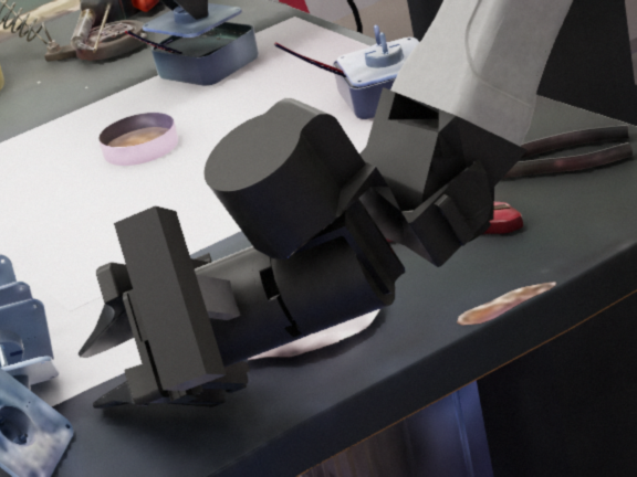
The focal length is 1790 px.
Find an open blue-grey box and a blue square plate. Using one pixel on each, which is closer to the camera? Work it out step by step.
Open blue-grey box: at (210, 53), depth ≈ 147.8 cm
Blue square plate: at (41, 367), depth ≈ 107.1 cm
Compare the depths: 107.1 < 147.8
Answer: blue square plate
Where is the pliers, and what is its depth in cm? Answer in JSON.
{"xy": [553, 162], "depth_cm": 120.7}
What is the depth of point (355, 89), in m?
1.341
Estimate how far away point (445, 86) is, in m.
0.950
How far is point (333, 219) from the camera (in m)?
0.921
